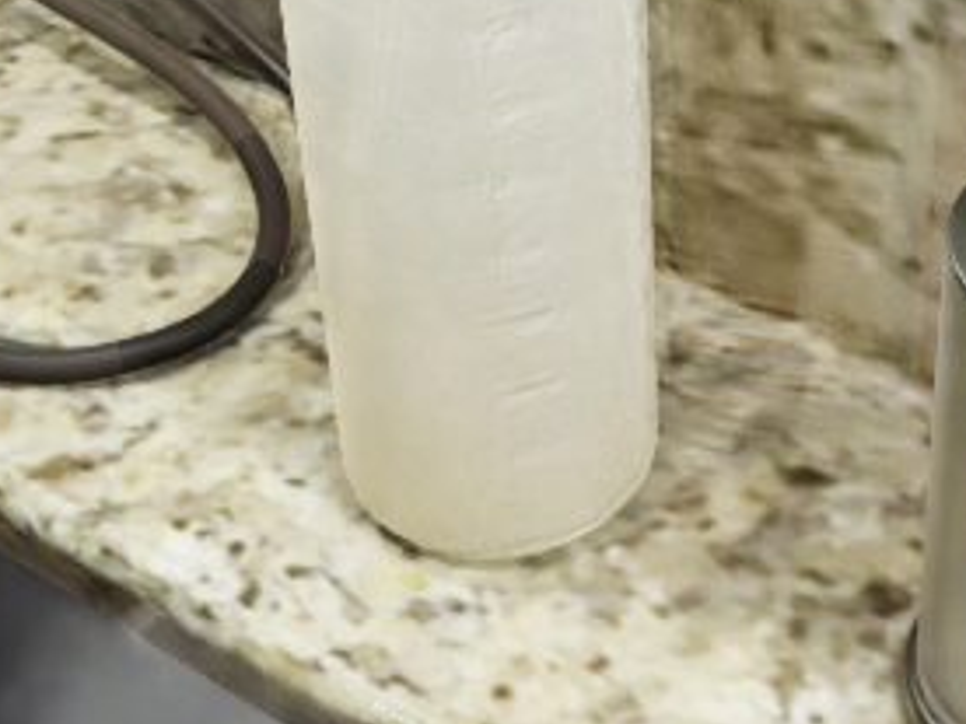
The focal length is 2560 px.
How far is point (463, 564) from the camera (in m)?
0.474
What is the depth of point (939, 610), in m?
0.422
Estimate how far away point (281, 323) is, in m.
0.526
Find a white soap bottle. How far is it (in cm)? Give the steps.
Location: (463, 414)
Edges: (291, 81), (646, 60)
Size in the image = sqrt((646 - 291)^2 + (81 - 60)^2) = 356 px
True size ≈ 5.9 cm
Depth = focal length * true size / size in the image = 2560 * 5.9 / 356 = 42.4 cm
